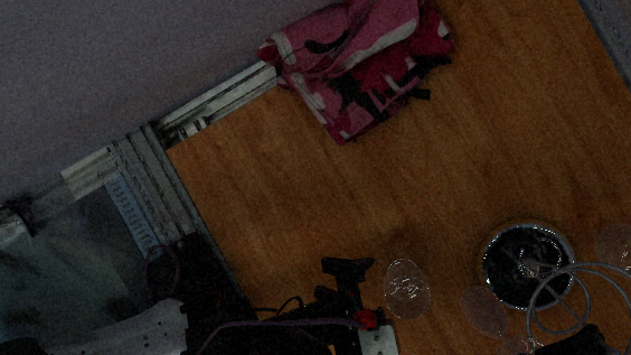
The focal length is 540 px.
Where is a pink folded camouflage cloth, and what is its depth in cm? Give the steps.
Position in the image: (360, 66)
Edge pixels: (300, 95), (442, 16)
Apparent size = √((442 - 300)² + (95 - 16)²) = 162 px
Physical size ≈ 25.4 cm
Distance = focal length · physical size / apparent size = 540 · 25.4 / 162 = 84.7 cm
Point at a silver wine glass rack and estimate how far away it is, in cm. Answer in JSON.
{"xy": [524, 276], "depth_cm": 85.3}
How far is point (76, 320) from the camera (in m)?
1.007
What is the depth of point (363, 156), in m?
0.906
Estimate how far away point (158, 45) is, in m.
0.564
